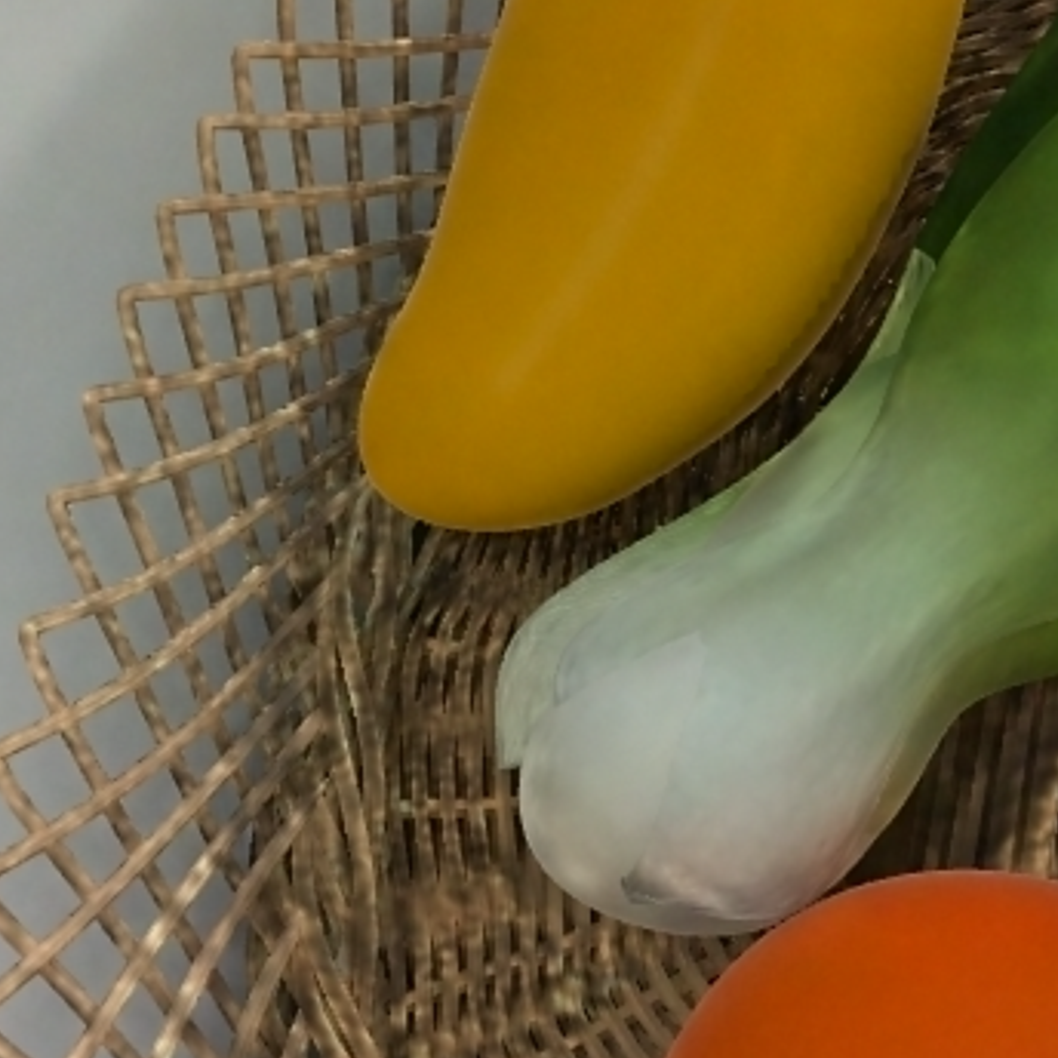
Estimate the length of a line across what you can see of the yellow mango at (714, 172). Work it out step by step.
Actual size ≈ 6.2 cm
Endpoints: (476, 86), (882, 233)
Size in pixels = √((882 − 476)² + (233 − 86)²) = 432 px
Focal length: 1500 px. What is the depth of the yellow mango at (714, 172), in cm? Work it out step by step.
Depth = focal length × actual size ÷ size in pixels = 1500 × 6.2 ÷ 432 = 21.5 cm
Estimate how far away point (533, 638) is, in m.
0.20
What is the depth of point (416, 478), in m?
0.21
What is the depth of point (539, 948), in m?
0.21
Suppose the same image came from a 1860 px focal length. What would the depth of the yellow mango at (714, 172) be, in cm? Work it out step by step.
Depth = focal length × actual size ÷ size in pixels = 1860 × 6.2 ÷ 432 = 26.7 cm
